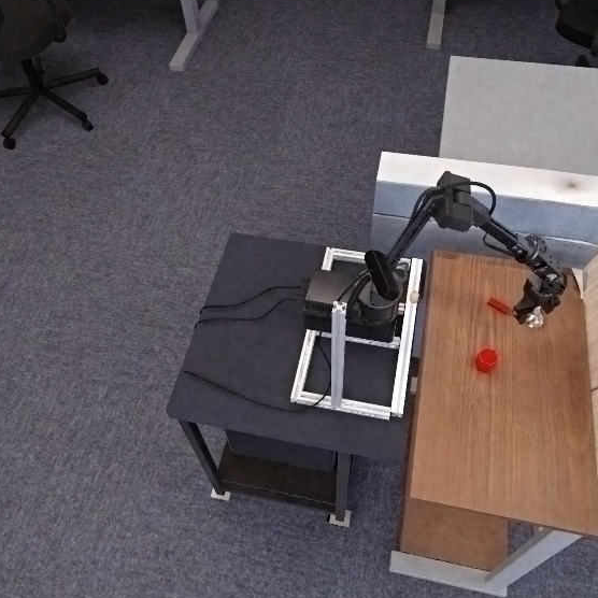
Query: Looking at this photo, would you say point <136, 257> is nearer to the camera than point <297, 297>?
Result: No.
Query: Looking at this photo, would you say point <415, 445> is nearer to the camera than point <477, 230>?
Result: Yes.
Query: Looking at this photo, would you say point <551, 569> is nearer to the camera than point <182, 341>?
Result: Yes.
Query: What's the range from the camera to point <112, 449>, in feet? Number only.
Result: 6.3
